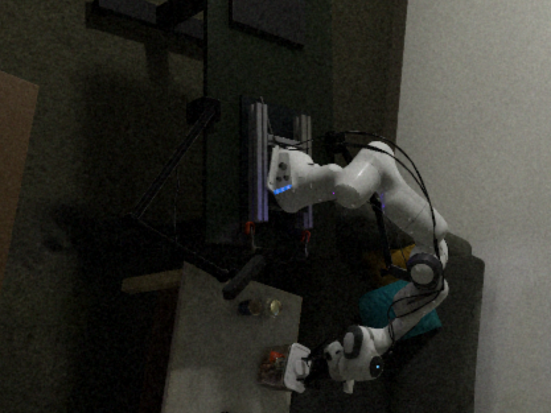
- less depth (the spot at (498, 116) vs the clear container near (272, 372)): The clear container near (272, 372)
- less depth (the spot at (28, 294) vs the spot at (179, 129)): The spot at (28, 294)
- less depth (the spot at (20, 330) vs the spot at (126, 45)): The spot at (20, 330)
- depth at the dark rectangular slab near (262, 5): 2.8 meters
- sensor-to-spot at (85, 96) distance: 3.2 meters
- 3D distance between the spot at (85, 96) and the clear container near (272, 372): 1.3 meters
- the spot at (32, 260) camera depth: 2.9 meters
